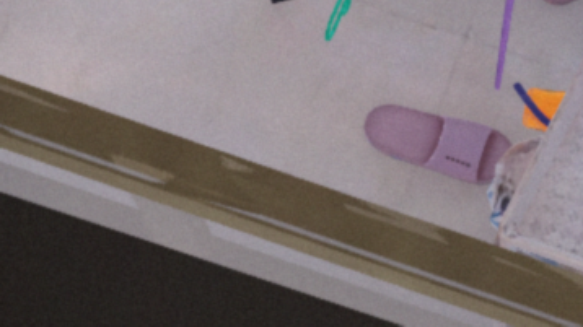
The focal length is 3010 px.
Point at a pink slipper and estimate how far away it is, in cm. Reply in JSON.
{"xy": [414, 135], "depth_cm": 535.2}
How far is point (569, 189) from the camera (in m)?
4.319
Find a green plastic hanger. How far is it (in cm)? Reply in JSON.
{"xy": [347, 0], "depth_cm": 408.0}
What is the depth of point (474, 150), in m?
5.304
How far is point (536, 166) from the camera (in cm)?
430.0
